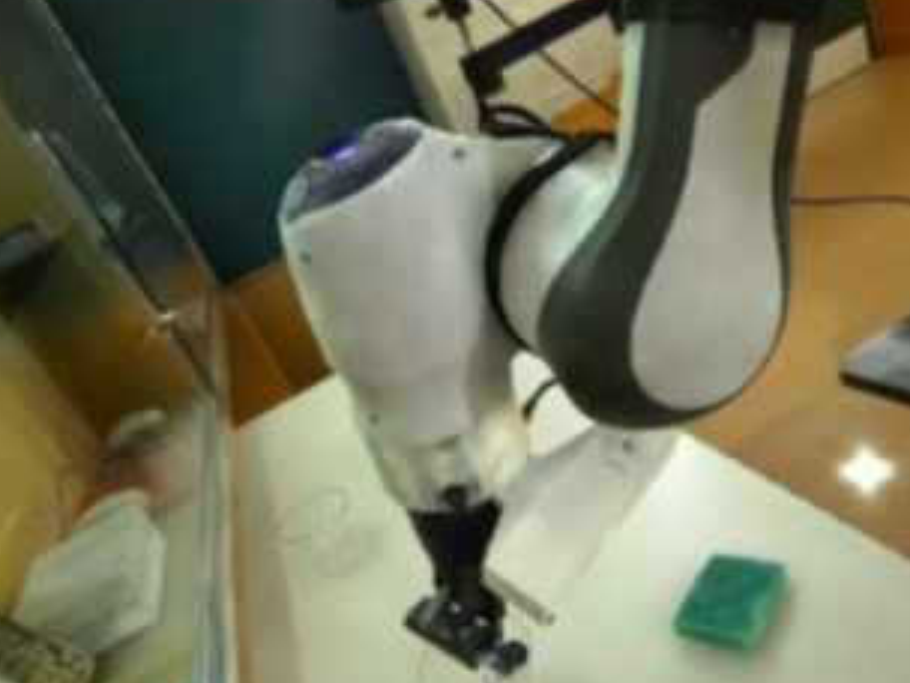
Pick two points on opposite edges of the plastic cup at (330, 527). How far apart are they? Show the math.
True size ≈ 7.3 cm
Opposite edges: (305, 553), (350, 509)
Size in the image = sqrt((350 - 305)^2 + (553 - 509)^2) = 63 px
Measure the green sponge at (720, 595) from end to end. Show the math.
True size ≈ 6.1 cm
Opposite edges: (695, 582), (768, 619)
Size in the image = sqrt((768 - 695)^2 + (619 - 582)^2) = 82 px
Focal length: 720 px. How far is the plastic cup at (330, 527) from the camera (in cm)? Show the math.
Distance = focal length * true size / size in the image = 720 * 7.3 / 63 = 83.4 cm
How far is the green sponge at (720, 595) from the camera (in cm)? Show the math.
Distance = focal length * true size / size in the image = 720 * 6.1 / 82 = 53.6 cm
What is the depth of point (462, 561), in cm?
41.3
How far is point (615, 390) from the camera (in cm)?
27.3
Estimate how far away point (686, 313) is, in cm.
25.3
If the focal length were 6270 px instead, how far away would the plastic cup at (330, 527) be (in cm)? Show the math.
Distance = focal length * true size / size in the image = 6270 * 7.3 / 63 = 726.5 cm
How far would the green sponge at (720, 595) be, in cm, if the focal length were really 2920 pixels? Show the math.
Distance = focal length * true size / size in the image = 2920 * 6.1 / 82 = 217.2 cm
